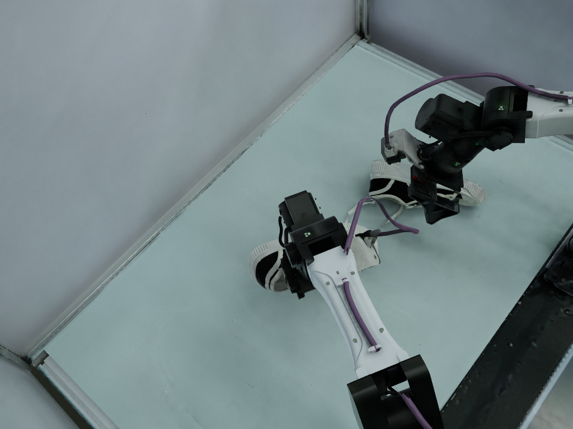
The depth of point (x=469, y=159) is 97.0 cm.
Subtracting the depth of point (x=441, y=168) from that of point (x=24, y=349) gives 25.4 cm.
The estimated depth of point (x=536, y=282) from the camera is 117.3 cm.
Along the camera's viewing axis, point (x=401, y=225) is 87.7 cm out.
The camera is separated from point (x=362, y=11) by 153.9 cm.
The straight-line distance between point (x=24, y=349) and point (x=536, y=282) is 108.1 cm.
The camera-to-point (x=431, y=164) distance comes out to 100.5 cm.
